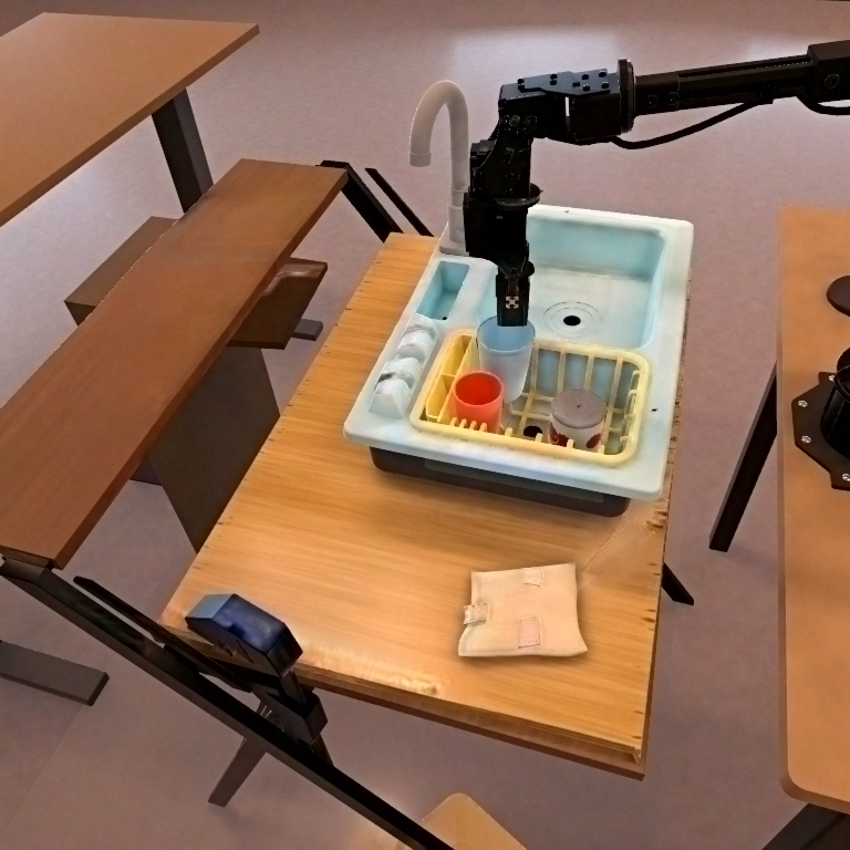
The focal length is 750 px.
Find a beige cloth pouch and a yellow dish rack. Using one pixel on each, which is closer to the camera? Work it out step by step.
Beige cloth pouch: at (535, 600), depth ≈ 58.7 cm
Yellow dish rack: at (438, 404), depth ≈ 66.2 cm
Comparison: 58.7 < 66.2
Closer to the camera: beige cloth pouch
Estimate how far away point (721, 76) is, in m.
0.502
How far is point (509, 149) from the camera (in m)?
0.559
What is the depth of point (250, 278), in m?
0.799
